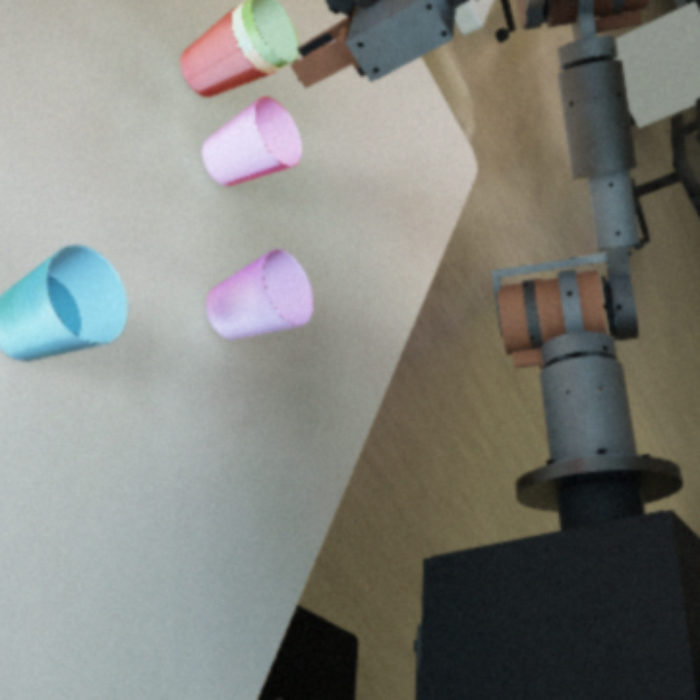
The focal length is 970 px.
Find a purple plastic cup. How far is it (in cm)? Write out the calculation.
Position in the image: (285, 298)
Edge pixels: (212, 325), (307, 278)
Apparent size = √((307 − 212)² + (325 − 278)²) = 106 px
True size ≈ 10.2 cm
Depth = focal length × true size ÷ apparent size = 970 × 10.2 ÷ 106 = 93.3 cm
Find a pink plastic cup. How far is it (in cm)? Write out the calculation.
Position in the image: (273, 128)
Edge pixels: (205, 168), (293, 123)
Apparent size = √((293 − 205)² + (168 − 123)²) = 99 px
True size ≈ 10.3 cm
Depth = focal length × true size ÷ apparent size = 970 × 10.3 ÷ 99 = 100.9 cm
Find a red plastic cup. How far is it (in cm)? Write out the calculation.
Position in the image: (215, 58)
Edge pixels: (205, 32), (235, 87)
Apparent size = √((235 − 205)² + (87 − 32)²) = 63 px
True size ≈ 6.1 cm
Depth = focal length × true size ÷ apparent size = 970 × 6.1 ÷ 63 = 93.9 cm
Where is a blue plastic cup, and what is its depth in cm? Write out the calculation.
Position in the image: (80, 314)
Edge pixels: (46, 259), (67, 353)
Apparent size = √((67 − 46)² + (353 − 259)²) = 96 px
True size ≈ 7.1 cm
Depth = focal length × true size ÷ apparent size = 970 × 7.1 ÷ 96 = 71.7 cm
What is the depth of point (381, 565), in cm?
239.6
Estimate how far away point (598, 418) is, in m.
1.05
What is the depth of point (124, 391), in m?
0.82
